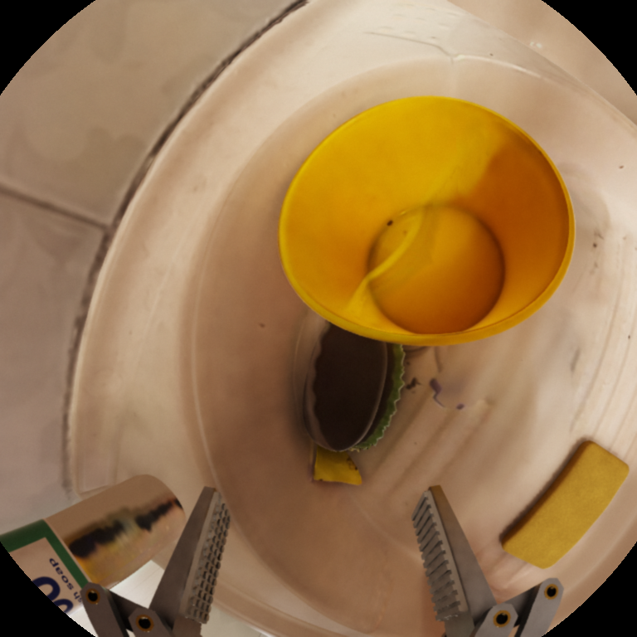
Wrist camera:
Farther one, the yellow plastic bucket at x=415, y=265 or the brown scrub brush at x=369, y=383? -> The yellow plastic bucket
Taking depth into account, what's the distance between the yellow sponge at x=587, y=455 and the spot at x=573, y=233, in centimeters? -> Around 17.5 cm
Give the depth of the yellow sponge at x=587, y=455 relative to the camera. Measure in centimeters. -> Around 11.1 cm
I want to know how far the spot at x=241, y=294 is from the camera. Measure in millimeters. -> Around 164 mm
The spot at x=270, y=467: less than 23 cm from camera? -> Yes
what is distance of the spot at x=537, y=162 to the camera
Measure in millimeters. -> Around 92 mm
